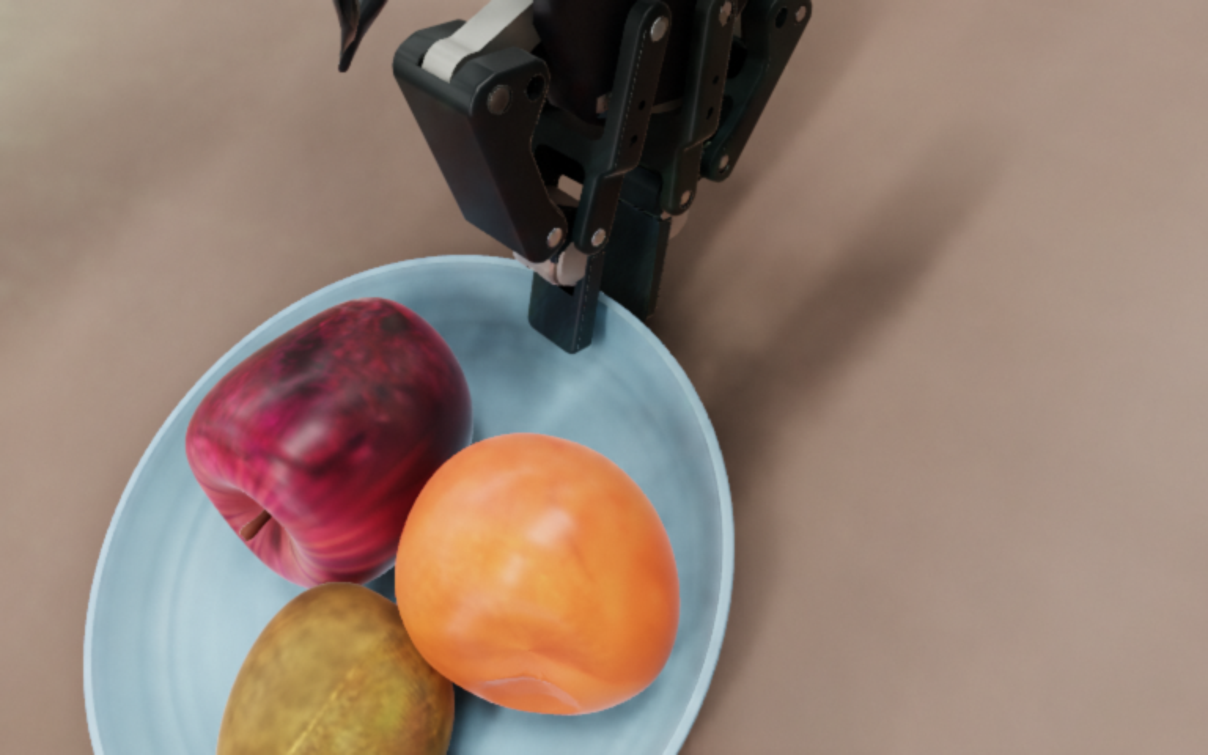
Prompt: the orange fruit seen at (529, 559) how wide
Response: 70 millimetres.

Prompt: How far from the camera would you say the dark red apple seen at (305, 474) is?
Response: 221 millimetres.

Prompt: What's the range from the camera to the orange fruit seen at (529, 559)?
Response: 202 millimetres.

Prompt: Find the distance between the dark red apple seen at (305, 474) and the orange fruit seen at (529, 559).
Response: 62 millimetres.

